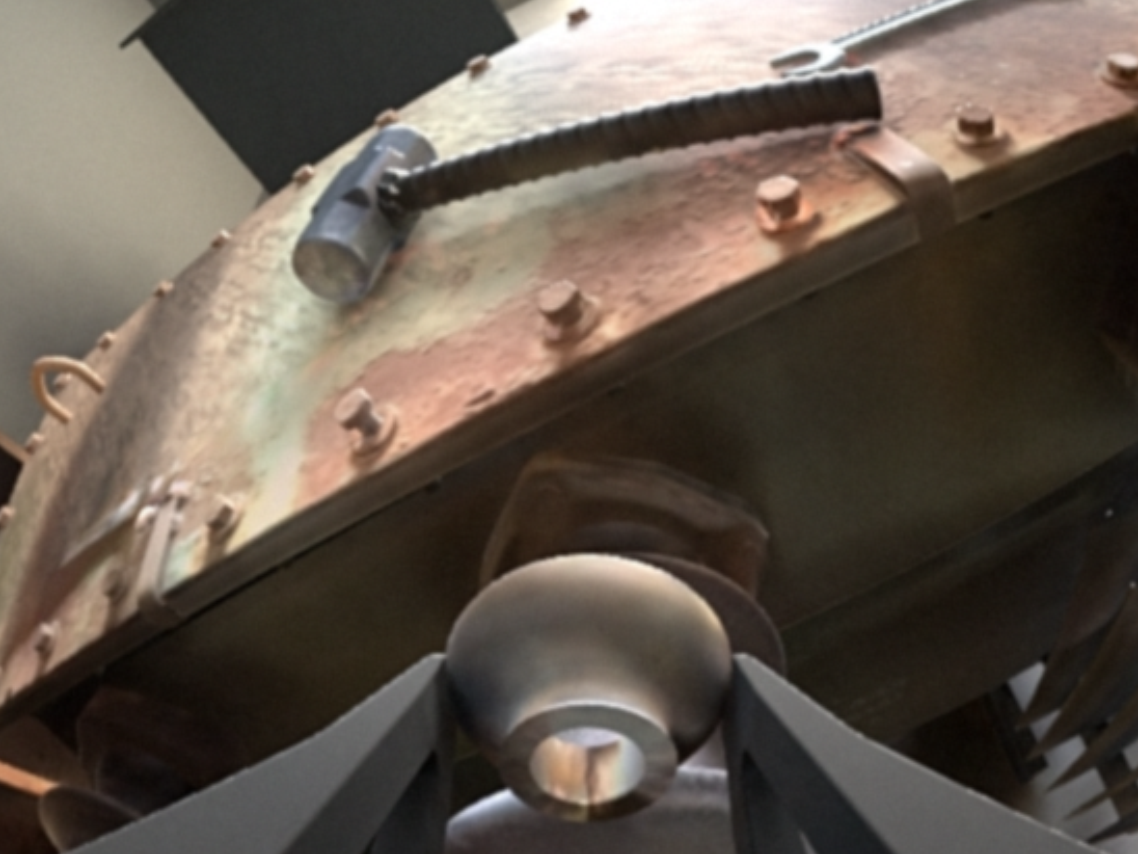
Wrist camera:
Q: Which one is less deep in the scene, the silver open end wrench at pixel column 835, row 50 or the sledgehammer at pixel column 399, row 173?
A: silver open end wrench
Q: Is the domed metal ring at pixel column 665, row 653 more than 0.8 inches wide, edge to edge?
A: Yes
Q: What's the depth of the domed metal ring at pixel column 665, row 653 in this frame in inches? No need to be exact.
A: 4
